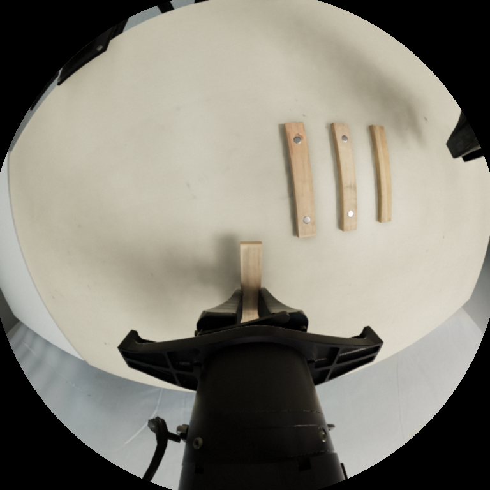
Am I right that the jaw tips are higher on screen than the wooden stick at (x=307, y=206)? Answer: No.
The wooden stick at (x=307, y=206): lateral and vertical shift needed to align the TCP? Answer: 0.052 meters right and 0.087 meters up to line up with the wooden stick at (x=307, y=206).
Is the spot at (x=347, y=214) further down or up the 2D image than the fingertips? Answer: The spot at (x=347, y=214) is further up in the 2D image.
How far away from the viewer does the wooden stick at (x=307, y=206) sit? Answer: I'd say 0.151 meters.
